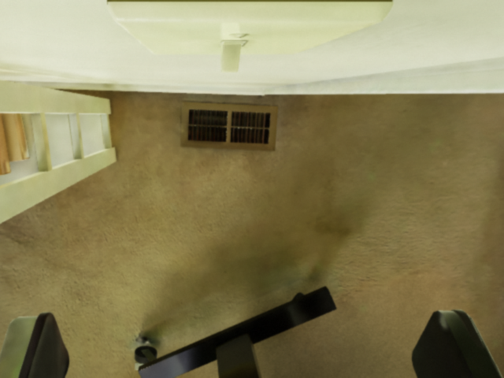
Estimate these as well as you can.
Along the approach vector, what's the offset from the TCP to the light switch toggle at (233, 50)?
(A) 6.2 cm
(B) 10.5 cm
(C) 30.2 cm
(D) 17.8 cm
B
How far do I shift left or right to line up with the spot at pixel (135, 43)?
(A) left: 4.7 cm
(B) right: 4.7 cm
A
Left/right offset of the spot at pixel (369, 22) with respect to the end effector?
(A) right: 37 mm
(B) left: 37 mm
A
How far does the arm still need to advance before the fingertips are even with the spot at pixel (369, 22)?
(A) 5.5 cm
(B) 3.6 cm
A
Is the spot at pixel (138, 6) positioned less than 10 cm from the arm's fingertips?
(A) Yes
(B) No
A
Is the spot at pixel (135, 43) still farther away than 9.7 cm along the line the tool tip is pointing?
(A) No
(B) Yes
B
